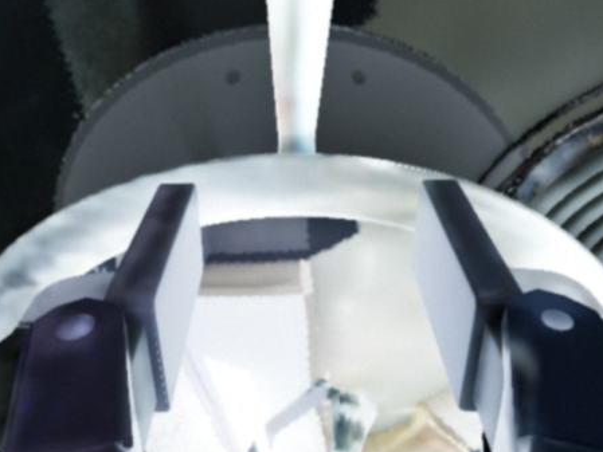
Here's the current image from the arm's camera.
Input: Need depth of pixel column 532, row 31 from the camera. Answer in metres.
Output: Estimated at 0.217 m.
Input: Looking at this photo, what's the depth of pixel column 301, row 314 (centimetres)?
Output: Its depth is about 22.2 cm.
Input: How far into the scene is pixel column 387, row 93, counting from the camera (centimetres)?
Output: Roughly 23.4 cm from the viewpoint.
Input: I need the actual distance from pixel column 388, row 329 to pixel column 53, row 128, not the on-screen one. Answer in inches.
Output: 6.7 in or so.
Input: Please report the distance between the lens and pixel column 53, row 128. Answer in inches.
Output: Close to 9.6 in.
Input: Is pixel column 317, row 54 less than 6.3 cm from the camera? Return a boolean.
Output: False
